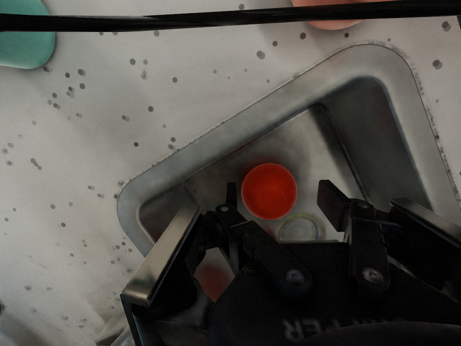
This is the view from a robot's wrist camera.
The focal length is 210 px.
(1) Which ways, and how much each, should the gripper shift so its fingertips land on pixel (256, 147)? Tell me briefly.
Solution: Shift 1.4 centimeters left, 2.5 centimeters up and 2.8 centimeters forward.
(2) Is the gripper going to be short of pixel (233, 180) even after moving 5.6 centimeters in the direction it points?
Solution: no
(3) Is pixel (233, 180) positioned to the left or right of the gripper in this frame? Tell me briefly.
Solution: left
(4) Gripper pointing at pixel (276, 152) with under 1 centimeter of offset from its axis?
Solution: no
